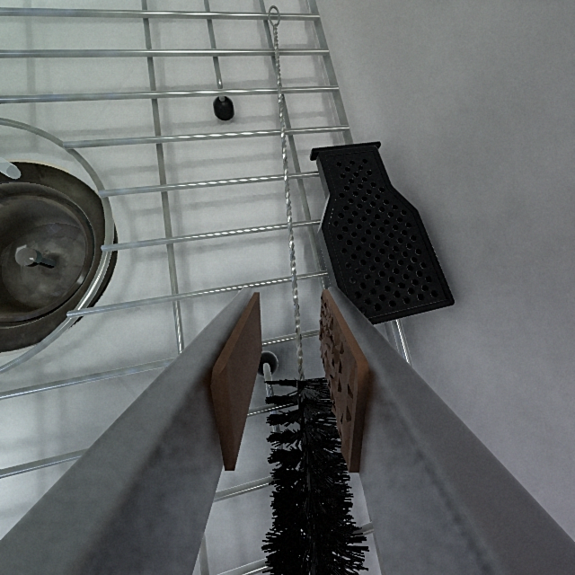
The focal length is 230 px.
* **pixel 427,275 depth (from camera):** 0.11 metres
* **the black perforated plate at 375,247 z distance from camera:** 0.11 metres
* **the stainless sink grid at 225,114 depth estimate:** 0.14 metres
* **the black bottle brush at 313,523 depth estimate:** 0.08 metres
